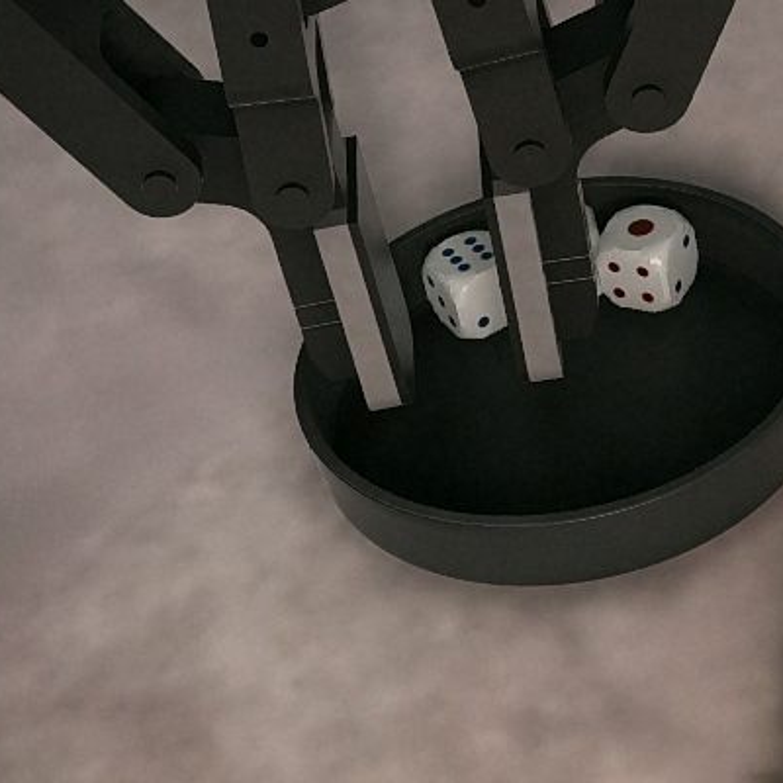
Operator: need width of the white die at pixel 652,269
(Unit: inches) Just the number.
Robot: 0.7
